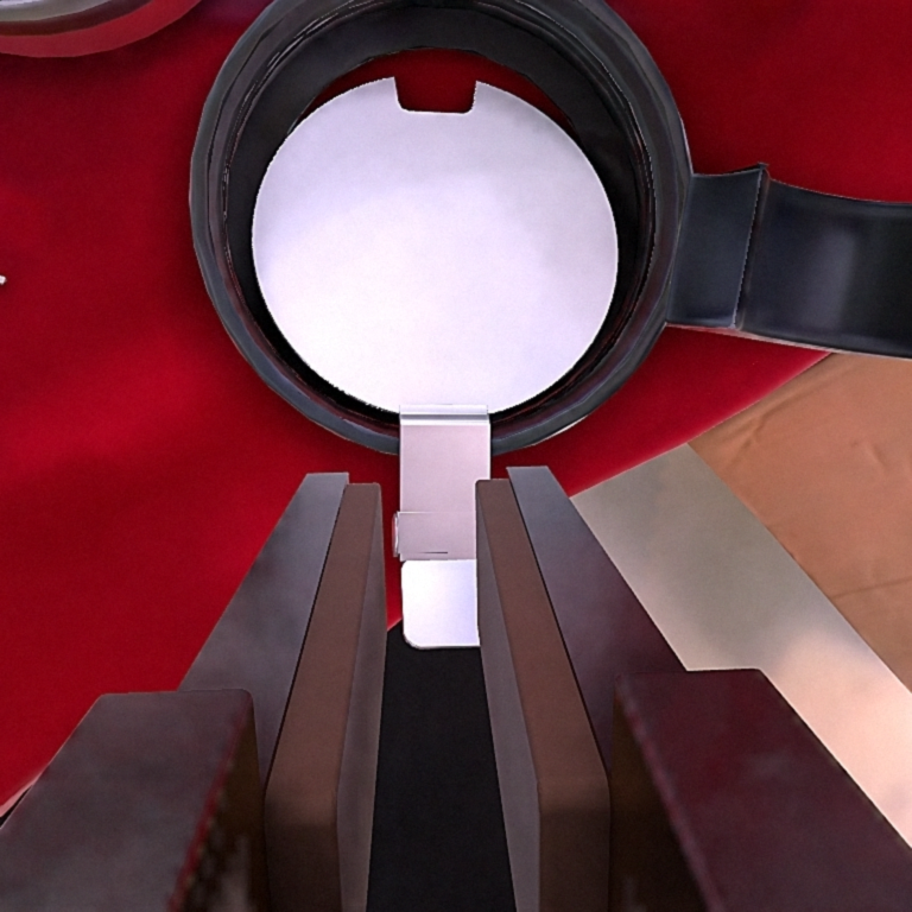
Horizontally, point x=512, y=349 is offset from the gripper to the right.
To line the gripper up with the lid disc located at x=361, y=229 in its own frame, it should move 1 centimeter to the left and 3 centimeters up.
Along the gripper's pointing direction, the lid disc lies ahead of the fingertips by 6 centimeters.
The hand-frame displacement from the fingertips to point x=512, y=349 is 1 centimeter right, 1 centimeter up and 6 centimeters forward.
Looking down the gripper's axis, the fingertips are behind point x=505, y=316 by 6 centimeters.
